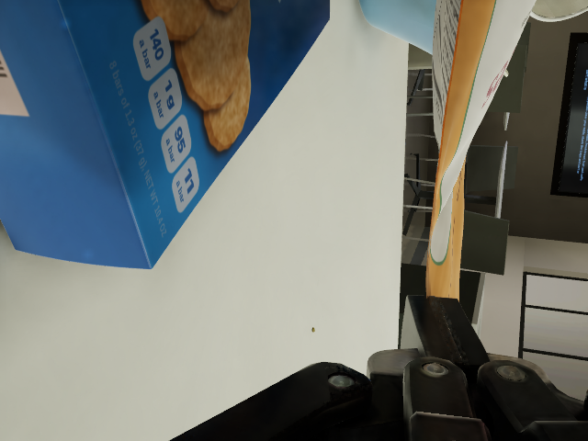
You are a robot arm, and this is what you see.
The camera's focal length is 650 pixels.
Who's closer to the camera, the surface at (158,47) or the orange packet located at (471,36)?
[a] the surface at (158,47)
[b] the orange packet located at (471,36)
Answer: [b]
Which one is deeper in the image, the surface at (566,4) or the surface at (33,319)?
[a] the surface at (33,319)
[b] the surface at (566,4)
Answer: [b]
How much further away from here is the surface at (306,34) than the surface at (229,436)?
[a] 0.467 m
[b] 0.123 m
[c] 0.240 m
[d] 0.911 m
Answer: [b]
